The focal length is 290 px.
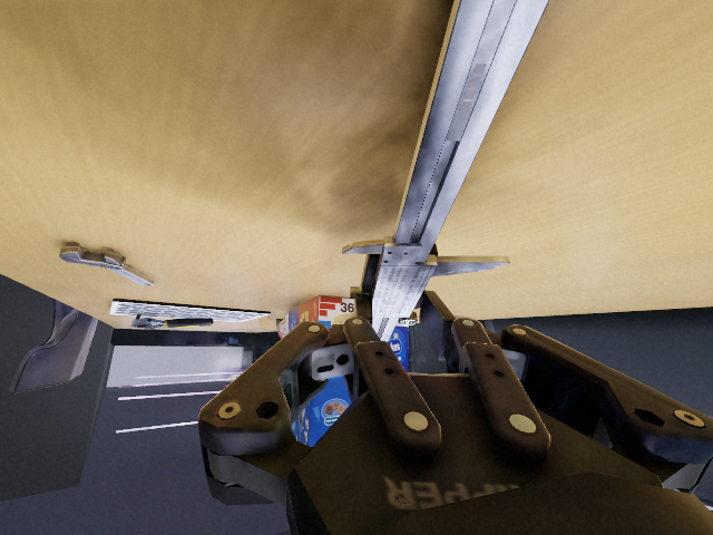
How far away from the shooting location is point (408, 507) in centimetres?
5.8

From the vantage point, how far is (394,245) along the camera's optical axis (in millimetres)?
113

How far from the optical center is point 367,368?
8.9 cm

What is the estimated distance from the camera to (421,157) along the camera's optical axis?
3.18 inches

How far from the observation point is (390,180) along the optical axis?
128 millimetres

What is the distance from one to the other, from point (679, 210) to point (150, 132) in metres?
0.243

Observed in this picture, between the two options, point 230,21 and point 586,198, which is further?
point 586,198

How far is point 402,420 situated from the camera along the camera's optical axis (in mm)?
70

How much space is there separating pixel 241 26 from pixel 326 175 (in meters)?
0.063

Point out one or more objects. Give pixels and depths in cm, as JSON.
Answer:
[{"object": "silver caliper", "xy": [448, 151], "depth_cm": 8.1}, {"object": "silver adjustable wrench", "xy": [106, 259], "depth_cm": 21.6}, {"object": "chair", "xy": [77, 339], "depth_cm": 95.4}]

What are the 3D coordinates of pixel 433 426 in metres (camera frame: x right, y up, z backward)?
(0.018, -0.037, -0.069)

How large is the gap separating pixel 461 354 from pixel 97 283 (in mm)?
455

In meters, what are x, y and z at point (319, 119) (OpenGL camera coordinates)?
(-0.012, 0.047, -0.093)

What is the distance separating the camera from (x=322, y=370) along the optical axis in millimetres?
118

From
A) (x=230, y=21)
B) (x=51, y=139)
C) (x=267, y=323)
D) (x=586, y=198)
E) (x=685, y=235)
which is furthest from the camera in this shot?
(x=267, y=323)

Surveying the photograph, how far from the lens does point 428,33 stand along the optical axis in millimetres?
68

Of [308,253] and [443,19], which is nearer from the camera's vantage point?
[443,19]
